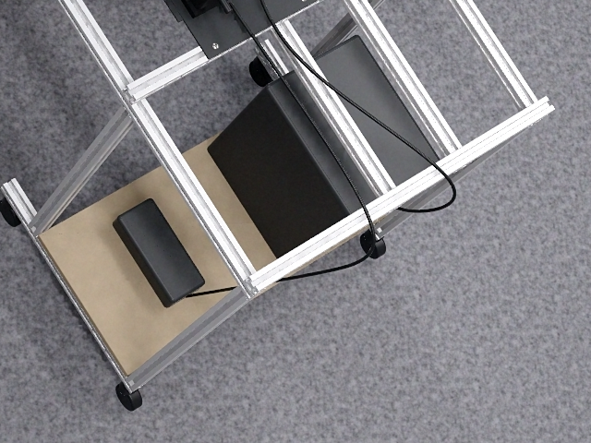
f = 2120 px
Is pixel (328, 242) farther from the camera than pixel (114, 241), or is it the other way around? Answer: pixel (114, 241)
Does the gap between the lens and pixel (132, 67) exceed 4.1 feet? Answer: Yes.
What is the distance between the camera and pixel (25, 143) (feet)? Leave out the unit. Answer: 9.8
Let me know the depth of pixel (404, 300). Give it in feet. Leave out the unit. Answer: 10.2
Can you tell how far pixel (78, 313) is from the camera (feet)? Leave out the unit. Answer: 9.6
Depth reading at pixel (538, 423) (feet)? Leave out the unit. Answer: 10.2
